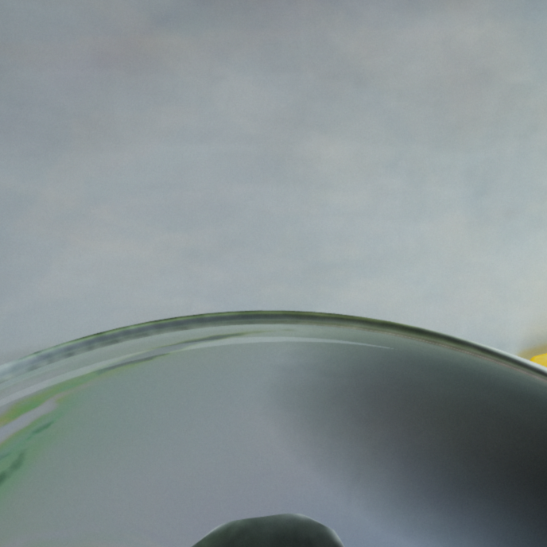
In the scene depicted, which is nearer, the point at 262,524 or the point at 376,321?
the point at 262,524

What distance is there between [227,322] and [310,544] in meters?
0.147

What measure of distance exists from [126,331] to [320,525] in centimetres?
14.7

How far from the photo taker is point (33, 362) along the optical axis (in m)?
0.226

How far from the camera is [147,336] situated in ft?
0.787

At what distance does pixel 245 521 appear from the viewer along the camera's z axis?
10.9cm

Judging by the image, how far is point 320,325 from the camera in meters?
0.250

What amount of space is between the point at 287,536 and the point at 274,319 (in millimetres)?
148

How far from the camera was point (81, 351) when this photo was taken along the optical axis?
23.1 centimetres

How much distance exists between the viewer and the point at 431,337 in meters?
0.249

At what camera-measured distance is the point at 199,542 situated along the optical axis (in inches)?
4.16

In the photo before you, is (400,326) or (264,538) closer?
(264,538)

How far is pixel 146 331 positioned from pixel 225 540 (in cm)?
14.3

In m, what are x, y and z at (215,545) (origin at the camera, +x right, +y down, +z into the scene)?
(-0.009, 0.042, 0.104)

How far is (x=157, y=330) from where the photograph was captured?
0.242 m

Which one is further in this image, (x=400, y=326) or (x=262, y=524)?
(x=400, y=326)

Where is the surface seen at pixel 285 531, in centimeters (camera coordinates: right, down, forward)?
(0.2, 4.1, 10.7)

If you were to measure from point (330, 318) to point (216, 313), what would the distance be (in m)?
0.043

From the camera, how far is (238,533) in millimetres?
106

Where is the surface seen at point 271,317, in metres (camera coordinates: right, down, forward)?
(-0.001, 0.017, 0.253)
